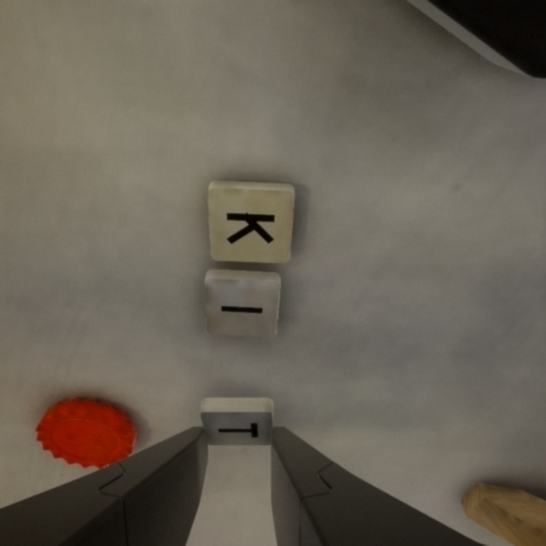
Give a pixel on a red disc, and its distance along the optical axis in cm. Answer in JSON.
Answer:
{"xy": [101, 438], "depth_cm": 14.1}

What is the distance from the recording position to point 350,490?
6.8 centimetres

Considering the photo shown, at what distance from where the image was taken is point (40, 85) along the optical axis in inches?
3.27

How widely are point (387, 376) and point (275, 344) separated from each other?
0.038 m

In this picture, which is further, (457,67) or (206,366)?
(206,366)

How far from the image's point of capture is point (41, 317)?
0.118 m

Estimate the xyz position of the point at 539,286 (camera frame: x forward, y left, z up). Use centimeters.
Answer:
(11.0, -7.1, -0.4)

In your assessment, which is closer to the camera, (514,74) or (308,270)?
(514,74)

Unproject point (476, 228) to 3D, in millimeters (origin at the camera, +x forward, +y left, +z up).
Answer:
(100, -49, 11)

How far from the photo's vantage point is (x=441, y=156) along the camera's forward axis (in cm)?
9.1

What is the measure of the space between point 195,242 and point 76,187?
3.0 centimetres

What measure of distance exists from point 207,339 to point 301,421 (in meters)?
0.049

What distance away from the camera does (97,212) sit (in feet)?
0.324

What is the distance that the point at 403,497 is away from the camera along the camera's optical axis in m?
0.172

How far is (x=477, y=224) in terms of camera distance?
0.100m

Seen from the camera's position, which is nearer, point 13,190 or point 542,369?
point 13,190

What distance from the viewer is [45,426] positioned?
136mm

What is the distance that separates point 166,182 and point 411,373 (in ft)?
0.303
